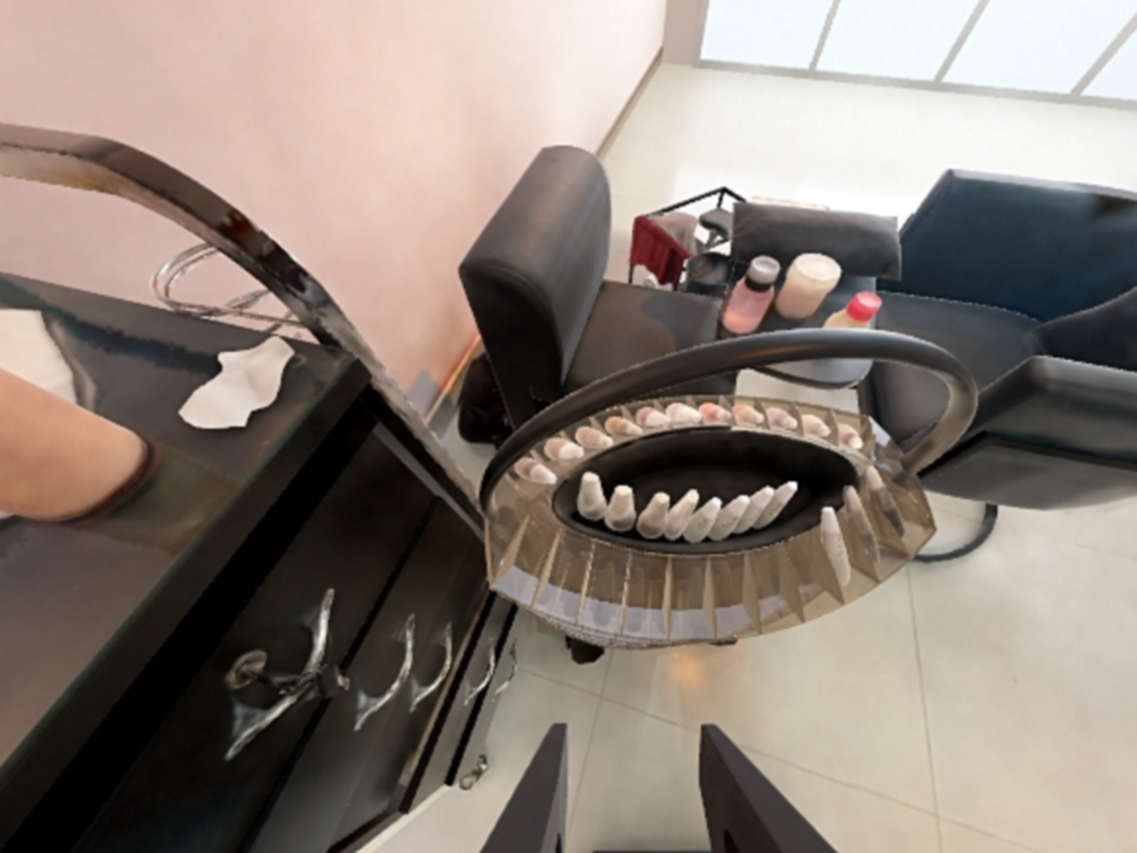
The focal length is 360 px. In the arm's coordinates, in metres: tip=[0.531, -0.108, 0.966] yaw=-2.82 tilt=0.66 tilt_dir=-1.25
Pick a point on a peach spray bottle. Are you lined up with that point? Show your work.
Peach spray bottle: pixel (81, 454)
Spot straight below the gripper: (601, 664)
Offset right in the picture: about -0.266 m
Offset up in the picture: about 0.107 m
Picture right, in the arm's axes = (cos(yaw), sin(yaw)) = (cos(-2.82), sin(-2.82)) = (-0.949, -0.316)
Picture up, in the arm's axes = (-sin(yaw), cos(yaw)) = (0.316, -0.949)
Move = offset right * picture right + offset up * picture up = -0.266 * (-0.949, -0.316) + 0.107 * (0.316, -0.949) = (0.286, -0.017) m
Goal = tip + move = (0.531, -0.108) + (0.286, -0.017) = (0.817, -0.125) m
Distance to move = sqrt(0.286^2 + (-0.017)^2) = 0.287 m
Lined up (within 0.02 m)? 0.287 >= 0.02, so no
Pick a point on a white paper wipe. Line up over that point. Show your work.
White paper wipe: pixel (238, 388)
Spot straight below the gripper: (601, 664)
Offset right in the picture: about -0.232 m
Offset up in the picture: about 0.165 m
Picture right, in the arm's axes = (cos(yaw), sin(yaw)) = (cos(-2.82), sin(-2.82)) = (-0.949, -0.316)
Picture up, in the arm's axes = (-sin(yaw), cos(yaw)) = (0.316, -0.949)
Move = offset right * picture right + offset up * picture up = -0.232 * (-0.949, -0.316) + 0.165 * (0.316, -0.949) = (0.272, -0.083) m
Goal = tip + move = (0.531, -0.108) + (0.272, -0.083) = (0.803, -0.191) m
Distance to move = sqrt(0.272^2 + (-0.083)^2) = 0.284 m
Lined up before the move (within 0.02 m)? 0.284 >= 0.02, so no
